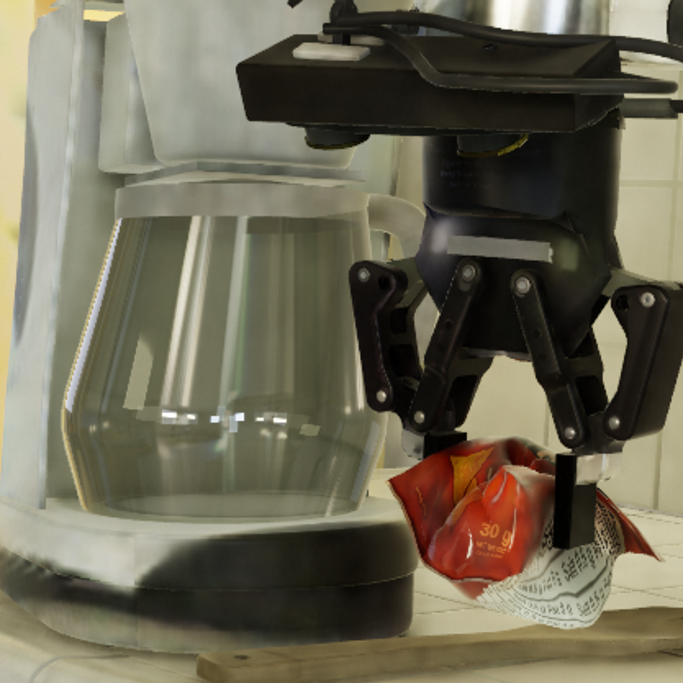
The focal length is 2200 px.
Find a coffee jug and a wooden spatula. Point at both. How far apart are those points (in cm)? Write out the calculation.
Coffee jug: pixel (184, 370), depth ≈ 95.3 cm
Wooden spatula: pixel (462, 651), depth ≈ 94.7 cm
Offset across the image ≈ 17.0 cm
Depth offset = 95.3 - 94.7 = 0.6 cm
Total distance = √(offset across the image² + depth offset²) = √(17.0² + 0.6²) = 17.0 cm
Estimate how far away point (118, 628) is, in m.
0.949
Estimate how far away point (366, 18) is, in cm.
75.6
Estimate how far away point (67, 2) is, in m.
1.029
